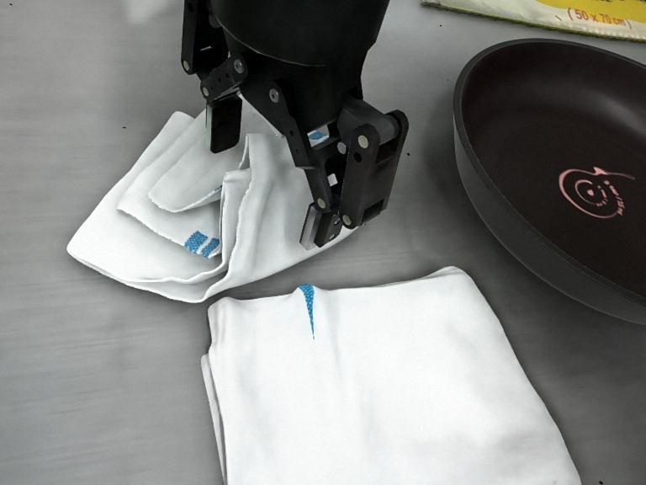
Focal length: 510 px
the spot at pixel (196, 382) camera depth - 11.5 in.
larger camera distance the spot at pixel (346, 200) or the spot at pixel (112, 3) - The spot at pixel (112, 3).
closest to lens, the spot at pixel (312, 284) or the spot at pixel (167, 356) - The spot at pixel (167, 356).
the spot at pixel (167, 261) depth (from camera) - 12.6 in.
measured depth of the spot at pixel (629, 167) - 19.2 in.
distance from the spot at pixel (167, 356) to the spot at pixel (346, 200) - 5.8 in.
Distance (the spot at pixel (629, 167), the spot at pixel (196, 382)) - 17.6 in.
